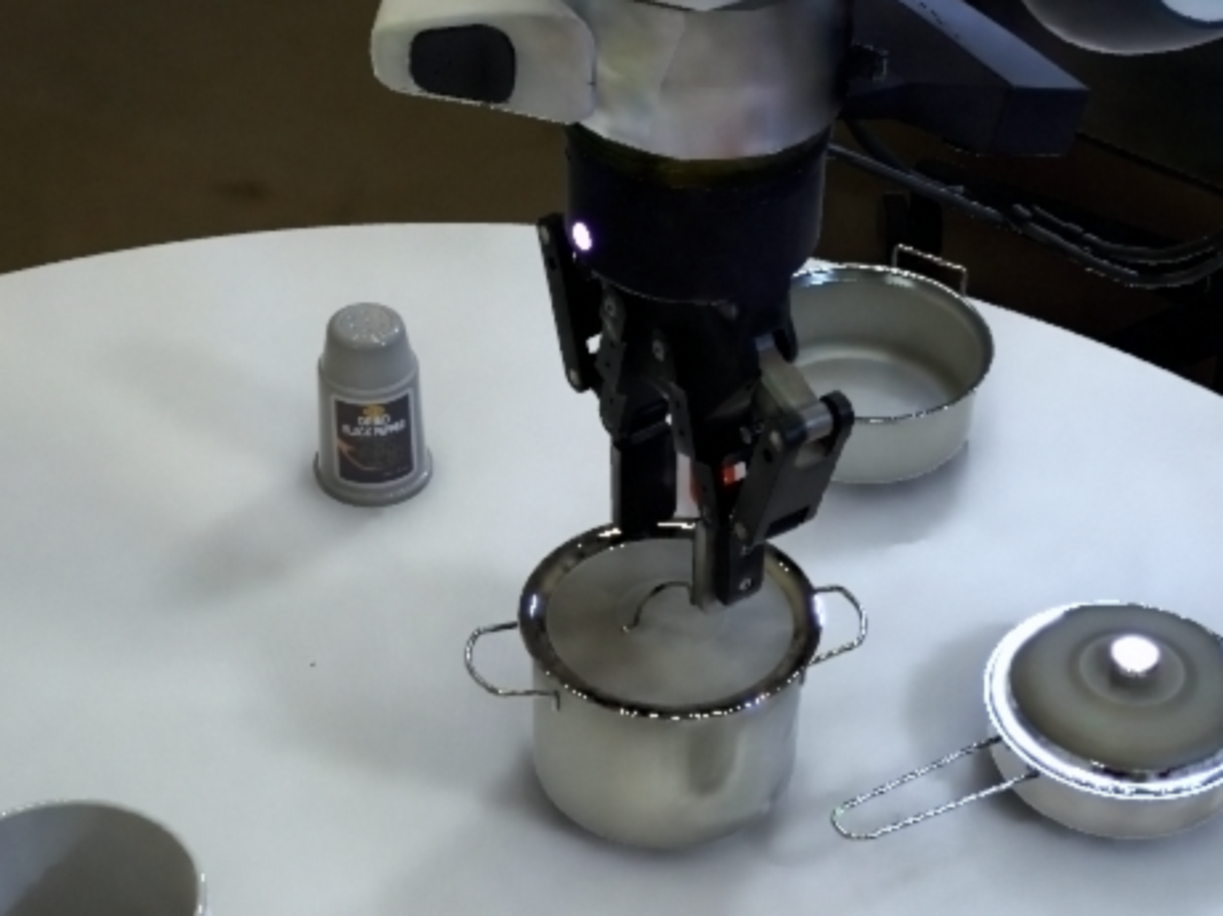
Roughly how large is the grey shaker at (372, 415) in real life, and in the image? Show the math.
Actual size ≈ 7.7 cm
Opposite edges: (372, 302), (372, 507)
Size in pixels = 507 - 302 = 205 px
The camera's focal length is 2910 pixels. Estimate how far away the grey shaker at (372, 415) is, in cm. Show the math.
Depth = focal length · actual size / size in pixels = 2910 · 7.7 / 205 = 109.3 cm
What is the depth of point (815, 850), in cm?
97.4
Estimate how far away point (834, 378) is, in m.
1.165
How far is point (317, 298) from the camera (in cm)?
118.1
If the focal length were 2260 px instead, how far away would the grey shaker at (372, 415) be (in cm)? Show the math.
Depth = focal length · actual size / size in pixels = 2260 · 7.7 / 205 = 84.9 cm
